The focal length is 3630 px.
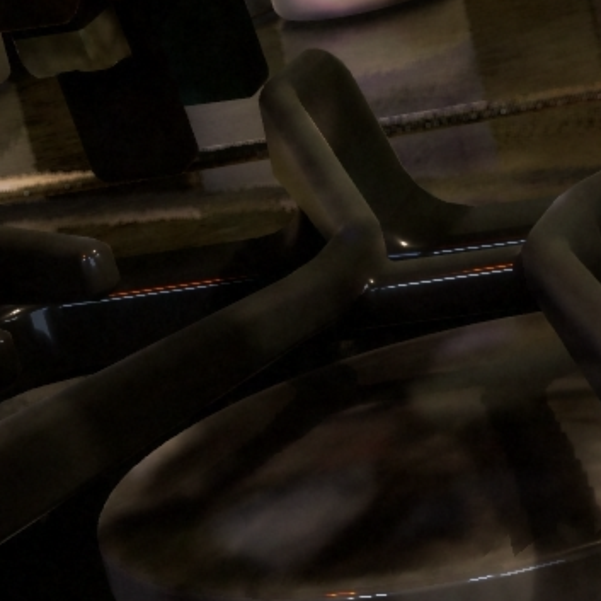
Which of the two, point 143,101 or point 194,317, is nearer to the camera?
point 194,317

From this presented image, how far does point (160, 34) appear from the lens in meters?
0.726

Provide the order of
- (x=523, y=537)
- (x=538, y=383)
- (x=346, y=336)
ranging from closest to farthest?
(x=523, y=537)
(x=538, y=383)
(x=346, y=336)

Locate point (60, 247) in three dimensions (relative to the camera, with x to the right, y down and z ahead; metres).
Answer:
(-0.029, -0.006, 0.435)

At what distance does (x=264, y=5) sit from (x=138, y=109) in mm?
178

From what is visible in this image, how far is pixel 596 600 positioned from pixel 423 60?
41.8cm

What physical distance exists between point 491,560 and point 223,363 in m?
0.038

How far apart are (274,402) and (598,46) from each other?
13.13 inches

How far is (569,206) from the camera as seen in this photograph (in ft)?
1.300

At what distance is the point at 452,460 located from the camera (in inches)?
15.20

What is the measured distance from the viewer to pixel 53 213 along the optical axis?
0.717 meters

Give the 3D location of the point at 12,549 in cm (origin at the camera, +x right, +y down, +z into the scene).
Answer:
(-4.0, 3.5, 50.5)

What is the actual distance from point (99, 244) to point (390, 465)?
0.195ft

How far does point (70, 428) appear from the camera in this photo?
37.0 centimetres

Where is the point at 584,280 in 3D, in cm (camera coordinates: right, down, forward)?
(2.9, -0.2, 36.7)

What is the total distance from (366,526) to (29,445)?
37 mm

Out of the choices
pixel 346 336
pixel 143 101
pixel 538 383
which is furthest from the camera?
pixel 143 101

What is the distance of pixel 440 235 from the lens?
510 mm

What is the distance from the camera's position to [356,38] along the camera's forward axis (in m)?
0.817

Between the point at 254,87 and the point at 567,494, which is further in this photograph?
the point at 254,87

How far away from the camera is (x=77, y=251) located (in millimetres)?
432

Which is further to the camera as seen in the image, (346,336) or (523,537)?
(346,336)

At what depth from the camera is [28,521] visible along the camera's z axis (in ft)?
1.201
